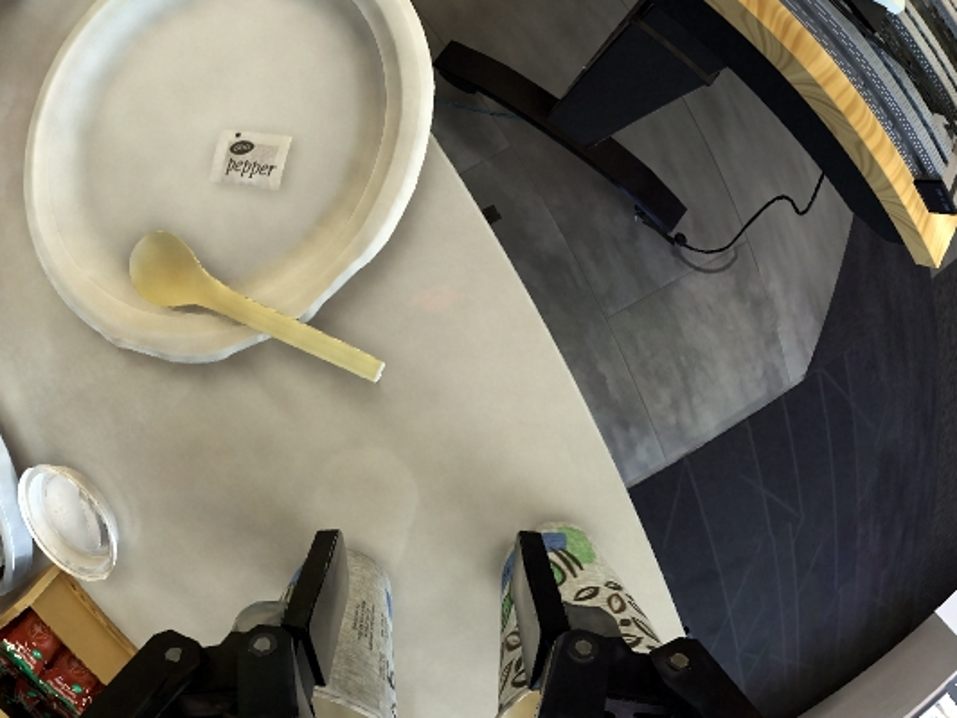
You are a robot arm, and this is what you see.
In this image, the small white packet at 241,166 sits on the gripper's left.
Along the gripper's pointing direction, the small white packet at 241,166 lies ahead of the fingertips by 11 cm.
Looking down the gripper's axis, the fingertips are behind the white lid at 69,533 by 11 cm.
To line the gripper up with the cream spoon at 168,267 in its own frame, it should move 13 cm left and 8 cm up.
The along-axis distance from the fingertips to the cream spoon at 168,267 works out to 11 cm.
